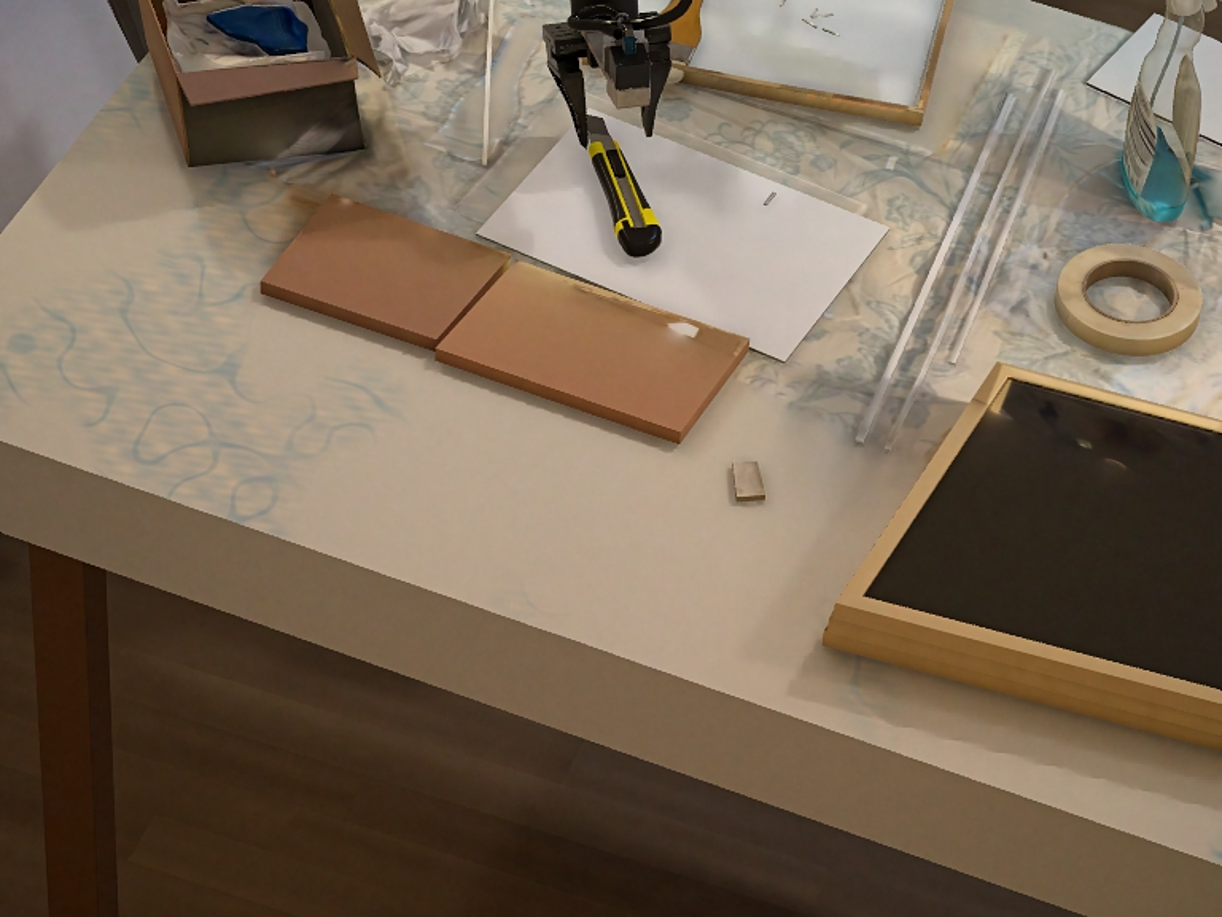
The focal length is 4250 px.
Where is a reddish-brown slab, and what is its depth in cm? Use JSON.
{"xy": [638, 373], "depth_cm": 343.4}
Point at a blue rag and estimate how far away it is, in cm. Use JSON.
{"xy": [277, 35], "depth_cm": 362.5}
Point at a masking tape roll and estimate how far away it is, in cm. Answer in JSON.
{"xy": [1183, 319], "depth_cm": 351.2}
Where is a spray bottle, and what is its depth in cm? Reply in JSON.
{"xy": [1162, 89], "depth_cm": 355.5}
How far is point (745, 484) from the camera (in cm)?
336.1
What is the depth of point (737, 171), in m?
3.64
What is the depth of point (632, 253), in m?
3.54
